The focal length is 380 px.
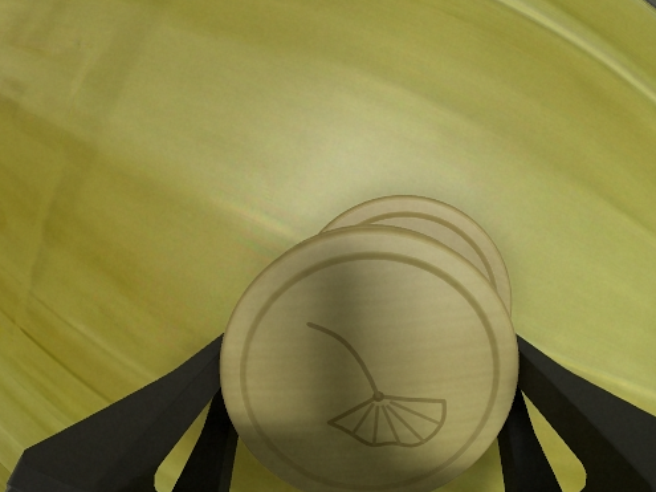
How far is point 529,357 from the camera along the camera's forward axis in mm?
81

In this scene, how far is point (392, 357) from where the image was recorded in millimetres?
87

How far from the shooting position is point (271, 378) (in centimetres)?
9.0

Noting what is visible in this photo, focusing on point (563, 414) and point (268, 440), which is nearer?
point (563, 414)

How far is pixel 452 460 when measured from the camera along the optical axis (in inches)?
3.38

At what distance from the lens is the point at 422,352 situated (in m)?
0.09

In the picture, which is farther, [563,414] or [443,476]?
[443,476]

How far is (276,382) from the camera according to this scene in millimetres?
90

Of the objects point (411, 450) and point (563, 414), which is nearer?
point (563, 414)

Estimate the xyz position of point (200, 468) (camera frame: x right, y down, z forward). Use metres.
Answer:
(-0.035, 0.061, 0.088)

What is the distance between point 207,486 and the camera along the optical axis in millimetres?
85

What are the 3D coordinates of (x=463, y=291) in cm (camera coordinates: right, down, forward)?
(3.2, 1.1, 8.5)

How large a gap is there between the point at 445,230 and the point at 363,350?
0.05 metres

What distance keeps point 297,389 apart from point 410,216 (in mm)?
65

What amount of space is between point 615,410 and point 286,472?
8.1cm

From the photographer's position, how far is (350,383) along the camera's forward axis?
3.48 inches

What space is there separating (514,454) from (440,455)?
0.02 m
